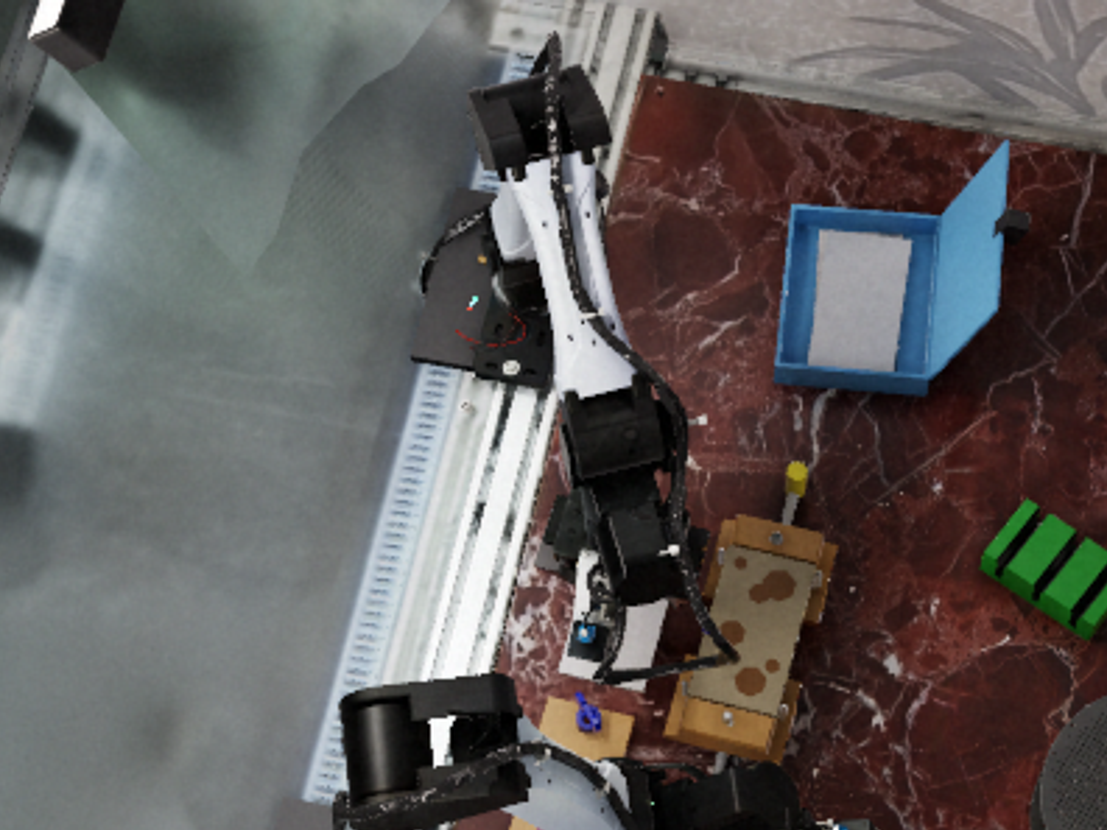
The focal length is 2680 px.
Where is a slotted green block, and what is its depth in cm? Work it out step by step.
Pixel: (1069, 582)
Opposite edges: (1034, 603), (1076, 541)
Size in the image = √((1076 - 1034)² + (603 - 541)²) = 75 px
True size ≈ 6.7 cm
Depth = focal length · true size / size in the image = 2680 · 6.7 / 75 = 239.4 cm
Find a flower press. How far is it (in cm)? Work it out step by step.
Pixel: (744, 736)
Opposite edges: (668, 719), (790, 729)
Size in the image = √((790 - 668)² + (729 - 719)²) = 122 px
True size ≈ 10.2 cm
Depth = focal length · true size / size in the image = 2680 · 10.2 / 122 = 224.1 cm
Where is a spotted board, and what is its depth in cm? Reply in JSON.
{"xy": [758, 585], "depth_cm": 225.7}
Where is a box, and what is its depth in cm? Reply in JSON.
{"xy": [932, 297], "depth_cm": 238.1}
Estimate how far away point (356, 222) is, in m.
2.485
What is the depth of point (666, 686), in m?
2.300
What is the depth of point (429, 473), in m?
2.385
